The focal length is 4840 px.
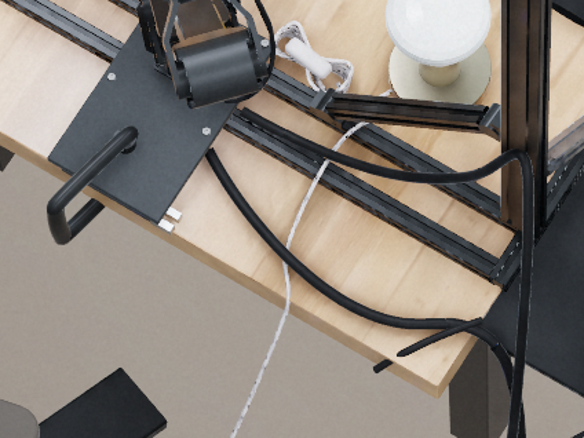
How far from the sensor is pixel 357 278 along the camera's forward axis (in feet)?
15.14

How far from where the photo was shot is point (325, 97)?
4.63 meters

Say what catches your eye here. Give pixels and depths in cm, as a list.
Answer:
- white desk lamp [451, 32]: 450.9 cm

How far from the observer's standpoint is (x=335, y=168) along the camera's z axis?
4630mm

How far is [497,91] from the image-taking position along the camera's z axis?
15.324ft

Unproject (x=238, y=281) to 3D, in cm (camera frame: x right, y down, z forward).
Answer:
(-5.1, 6.0, 465.5)

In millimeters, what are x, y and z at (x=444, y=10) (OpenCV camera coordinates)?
(142, -195, 4515)

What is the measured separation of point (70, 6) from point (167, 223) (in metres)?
0.25

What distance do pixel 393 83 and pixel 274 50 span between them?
0.14m

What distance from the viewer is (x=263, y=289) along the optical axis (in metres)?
4.63

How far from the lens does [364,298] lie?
181.39 inches

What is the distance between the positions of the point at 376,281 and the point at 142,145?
0.26 meters

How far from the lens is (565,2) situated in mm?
4674

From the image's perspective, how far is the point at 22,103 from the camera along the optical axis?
4.69m

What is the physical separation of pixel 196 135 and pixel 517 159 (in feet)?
1.26
